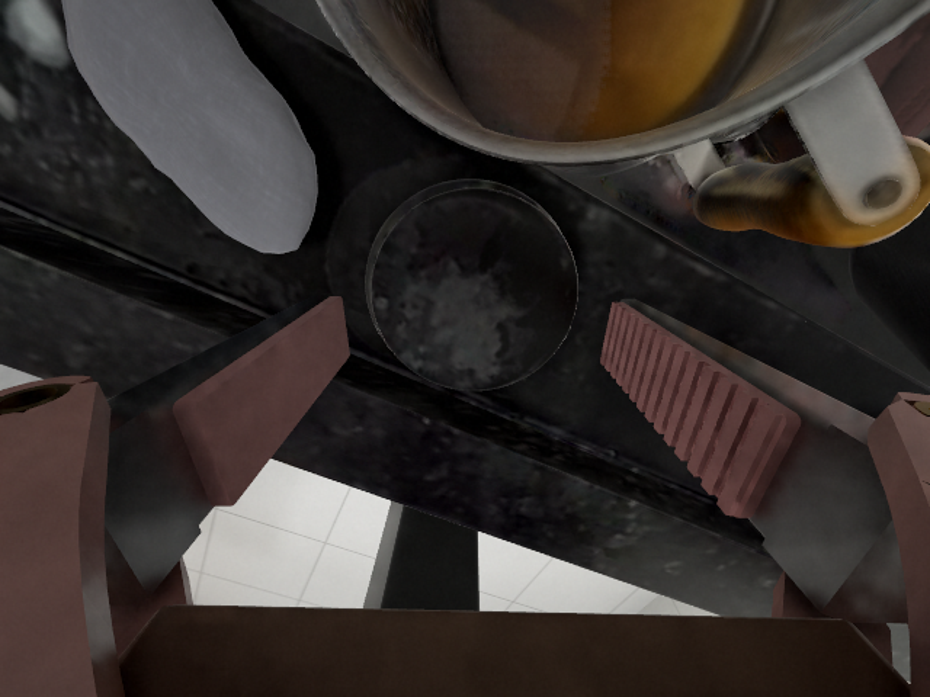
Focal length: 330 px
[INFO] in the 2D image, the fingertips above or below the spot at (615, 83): Below.
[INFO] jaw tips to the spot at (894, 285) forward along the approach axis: 3.5 centimetres.
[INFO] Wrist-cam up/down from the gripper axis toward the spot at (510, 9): Up.
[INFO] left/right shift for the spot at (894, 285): Right: 17.9 centimetres.
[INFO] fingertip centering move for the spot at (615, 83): Right: 6.2 centimetres, up: 8.3 centimetres.
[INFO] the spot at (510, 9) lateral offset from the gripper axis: Right: 1.5 centimetres.
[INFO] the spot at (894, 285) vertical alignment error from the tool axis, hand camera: Up: 0.3 centimetres.
